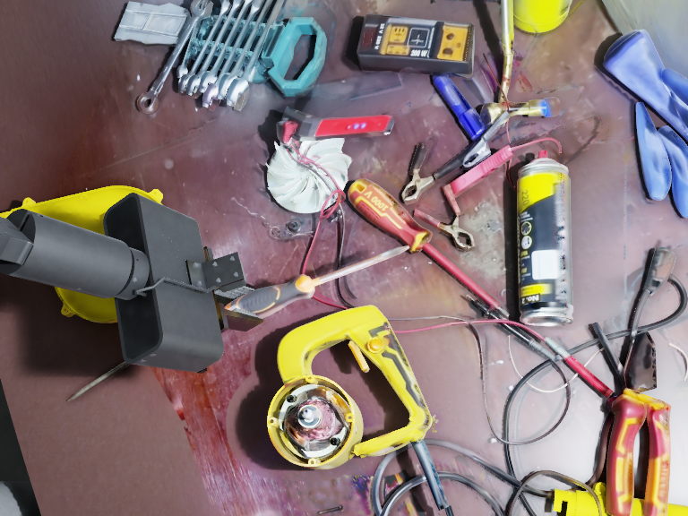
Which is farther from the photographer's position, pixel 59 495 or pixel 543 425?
pixel 59 495

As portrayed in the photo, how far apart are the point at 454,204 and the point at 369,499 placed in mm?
321

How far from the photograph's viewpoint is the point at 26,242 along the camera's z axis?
51.2 centimetres

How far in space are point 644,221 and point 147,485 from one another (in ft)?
1.943

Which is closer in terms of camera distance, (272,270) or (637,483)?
(637,483)

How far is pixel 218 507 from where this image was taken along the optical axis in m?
0.772

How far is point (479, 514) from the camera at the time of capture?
725mm

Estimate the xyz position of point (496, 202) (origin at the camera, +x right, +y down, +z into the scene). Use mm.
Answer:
(167, -60, 815)

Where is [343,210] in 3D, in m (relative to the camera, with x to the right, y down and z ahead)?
(-0.001, -0.053, 0.841)

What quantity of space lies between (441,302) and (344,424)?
175mm

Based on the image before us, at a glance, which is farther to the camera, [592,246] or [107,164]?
[107,164]

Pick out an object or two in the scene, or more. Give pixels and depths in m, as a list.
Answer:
- red cable (340, 192): 0.819 m
- black yellow spray can (541, 279): 0.727 m
- blue glove (658, 83): 0.785 m

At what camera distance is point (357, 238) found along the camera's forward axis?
0.832 meters

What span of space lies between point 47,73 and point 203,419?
511 mm

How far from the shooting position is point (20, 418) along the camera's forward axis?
0.840 meters

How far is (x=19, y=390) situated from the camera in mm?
851

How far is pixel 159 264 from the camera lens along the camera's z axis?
613 millimetres

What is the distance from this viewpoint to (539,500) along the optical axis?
2.358ft
